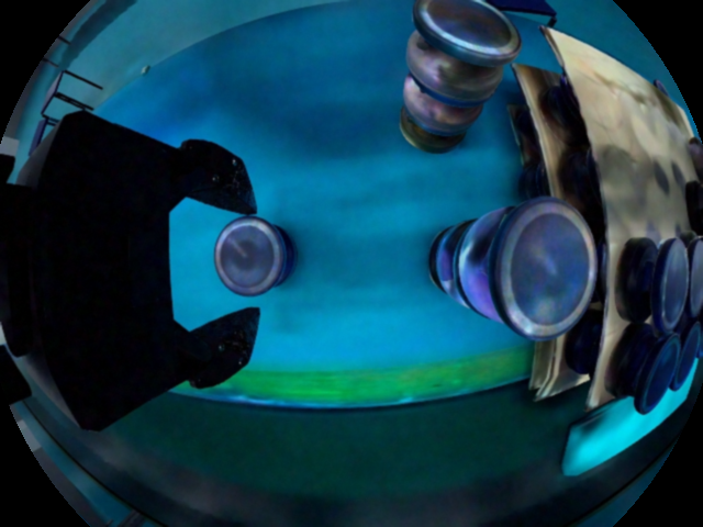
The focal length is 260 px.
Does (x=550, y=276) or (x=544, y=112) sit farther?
(x=544, y=112)

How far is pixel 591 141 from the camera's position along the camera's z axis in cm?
10.6

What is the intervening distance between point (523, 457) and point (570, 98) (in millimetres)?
403

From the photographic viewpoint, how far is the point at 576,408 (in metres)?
0.210

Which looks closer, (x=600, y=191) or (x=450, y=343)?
(x=600, y=191)

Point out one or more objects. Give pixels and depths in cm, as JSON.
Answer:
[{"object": "beige sheet", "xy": [631, 209], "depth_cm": 10.3}]

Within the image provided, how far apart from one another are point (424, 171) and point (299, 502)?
444mm

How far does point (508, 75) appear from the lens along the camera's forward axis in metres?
0.194

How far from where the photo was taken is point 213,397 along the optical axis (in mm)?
235

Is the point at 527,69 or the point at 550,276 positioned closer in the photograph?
the point at 550,276

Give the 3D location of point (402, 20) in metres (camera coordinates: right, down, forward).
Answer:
(0.060, -0.287, 0.200)

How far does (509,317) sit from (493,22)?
0.495 ft

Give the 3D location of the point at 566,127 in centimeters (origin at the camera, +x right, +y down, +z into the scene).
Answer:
(17.3, -11.0, 13.4)

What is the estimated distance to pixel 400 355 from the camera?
0.705ft

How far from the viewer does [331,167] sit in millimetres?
214

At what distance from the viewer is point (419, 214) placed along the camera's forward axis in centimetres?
20.9

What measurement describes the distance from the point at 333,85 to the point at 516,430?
0.440 metres

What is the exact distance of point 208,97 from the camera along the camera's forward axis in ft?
0.729
